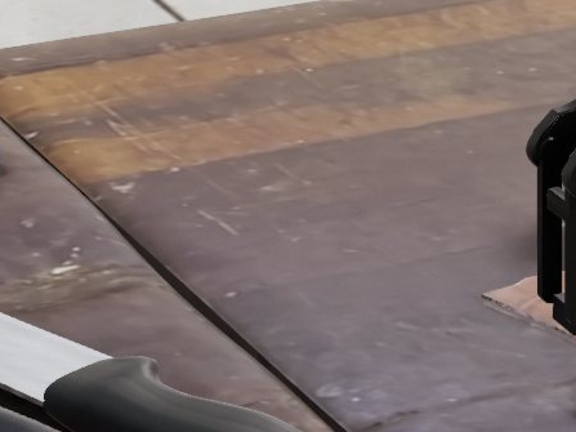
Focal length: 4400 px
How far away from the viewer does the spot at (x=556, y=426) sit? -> 1.19m
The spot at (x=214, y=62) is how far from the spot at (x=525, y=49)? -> 0.10m
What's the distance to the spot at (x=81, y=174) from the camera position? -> 1.34m
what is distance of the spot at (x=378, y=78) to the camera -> 1.41m
